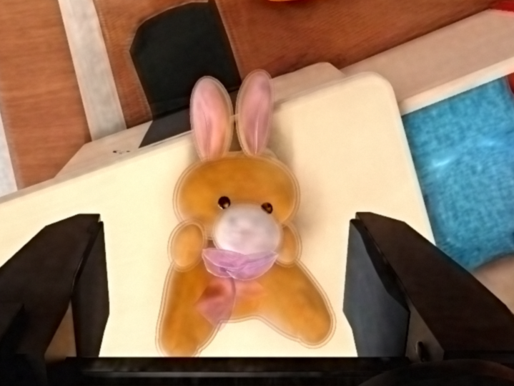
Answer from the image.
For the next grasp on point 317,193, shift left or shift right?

It's right for point 317,193.

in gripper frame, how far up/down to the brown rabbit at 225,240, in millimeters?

Move the gripper 11 millimeters down.

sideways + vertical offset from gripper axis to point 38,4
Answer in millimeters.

It's 92 millimeters left and 43 millimeters up in the gripper's frame.

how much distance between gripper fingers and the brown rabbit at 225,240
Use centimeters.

roughly 3.1 centimeters

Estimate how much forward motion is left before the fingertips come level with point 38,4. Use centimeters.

Roughly 17.2 centimeters.

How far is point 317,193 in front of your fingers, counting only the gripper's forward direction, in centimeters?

About 6.5 centimeters, forward only.

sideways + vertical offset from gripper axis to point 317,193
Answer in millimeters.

The sideways and vertical offset from the gripper's axis to point 317,193 is 32 millimeters right and 13 millimeters down.

